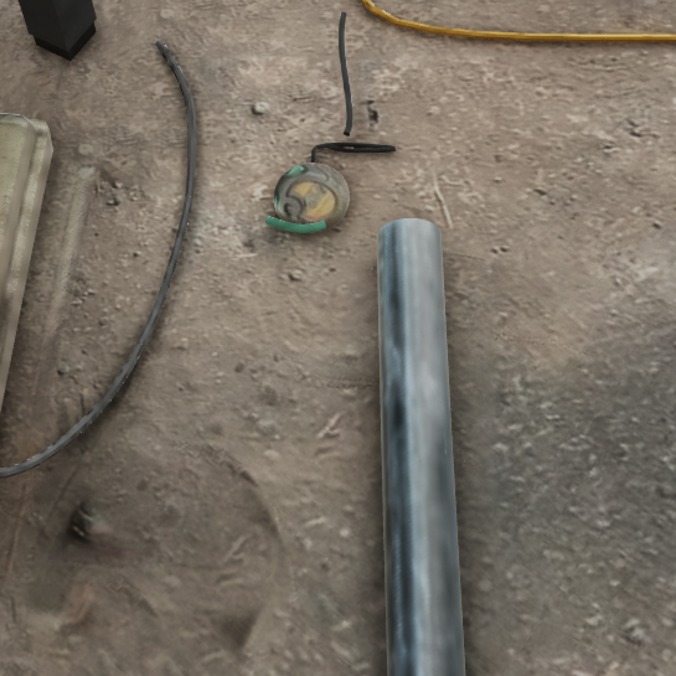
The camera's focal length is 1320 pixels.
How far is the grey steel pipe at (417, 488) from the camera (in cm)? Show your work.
True size ≈ 5.0 cm
Edge pixels: (382, 490), (455, 487)
Size in pixels = √((455 - 382)² + (490 - 487)²) = 73 px
Depth = focal length × true size / size in pixels = 1320 × 5.0 / 73 = 90.4 cm
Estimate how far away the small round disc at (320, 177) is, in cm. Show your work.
True size ≈ 5.1 cm
Edge pixels: (302, 163), (349, 200)
Size in pixels = √((349 - 302)² + (200 - 163)²) = 60 px
Depth = focal length × true size / size in pixels = 1320 × 5.1 / 60 = 112.2 cm
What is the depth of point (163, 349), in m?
1.035
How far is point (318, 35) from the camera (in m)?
1.184
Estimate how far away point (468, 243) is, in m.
1.056
